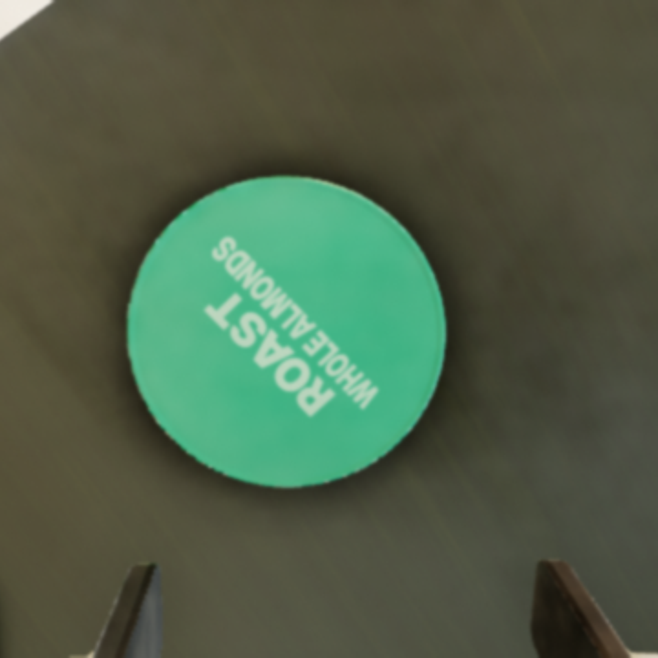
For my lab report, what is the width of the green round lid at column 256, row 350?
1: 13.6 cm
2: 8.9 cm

2

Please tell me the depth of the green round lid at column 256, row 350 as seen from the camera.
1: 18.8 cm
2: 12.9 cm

1

